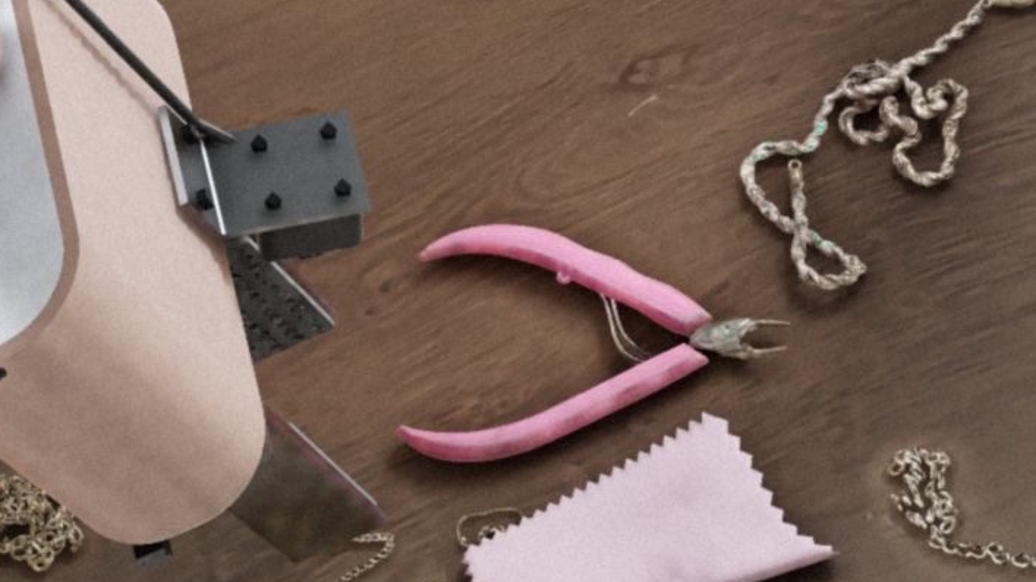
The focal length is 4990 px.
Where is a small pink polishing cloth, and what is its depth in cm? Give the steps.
Location: (597, 575)
Opposite edges: (470, 581), (761, 486)
Size in the image = sqrt((761 - 470)**2 + (581 - 486)**2) = 306 px
Physical size ~ 7.9 cm
Distance = focal length * physical size / size in the image = 4990 * 7.9 / 306 = 128.8 cm
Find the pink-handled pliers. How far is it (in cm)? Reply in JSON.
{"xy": [717, 336], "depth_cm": 130.5}
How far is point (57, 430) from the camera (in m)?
1.057
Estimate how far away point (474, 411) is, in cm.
132.4
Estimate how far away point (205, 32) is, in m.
1.402
